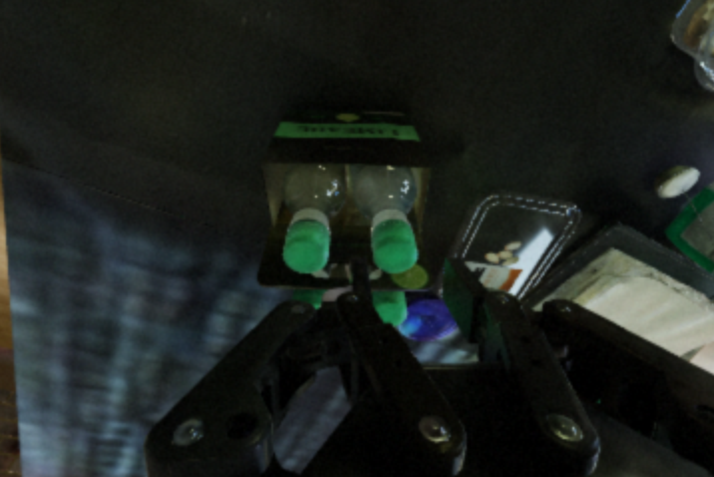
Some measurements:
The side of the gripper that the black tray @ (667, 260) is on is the right.
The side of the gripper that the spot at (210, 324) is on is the left.
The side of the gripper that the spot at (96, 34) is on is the left.
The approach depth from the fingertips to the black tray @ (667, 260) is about 186 millimetres.
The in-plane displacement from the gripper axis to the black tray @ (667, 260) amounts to 333 millimetres to the right and 82 millimetres down.
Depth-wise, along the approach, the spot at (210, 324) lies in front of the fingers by 280 millimetres.
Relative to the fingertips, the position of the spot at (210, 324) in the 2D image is lower.
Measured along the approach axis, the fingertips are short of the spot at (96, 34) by 157 millimetres.
